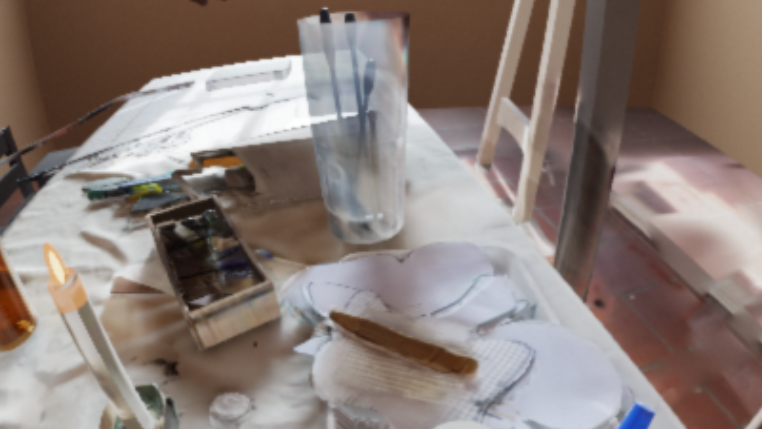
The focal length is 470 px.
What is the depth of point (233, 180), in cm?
63.6
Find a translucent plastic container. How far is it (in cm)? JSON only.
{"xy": [364, 124], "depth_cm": 43.9}
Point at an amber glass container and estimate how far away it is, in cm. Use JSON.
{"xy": [10, 306], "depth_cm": 32.2}
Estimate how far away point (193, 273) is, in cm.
40.9
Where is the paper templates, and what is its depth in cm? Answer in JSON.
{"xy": [519, 357], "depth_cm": 35.3}
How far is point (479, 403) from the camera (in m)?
0.32
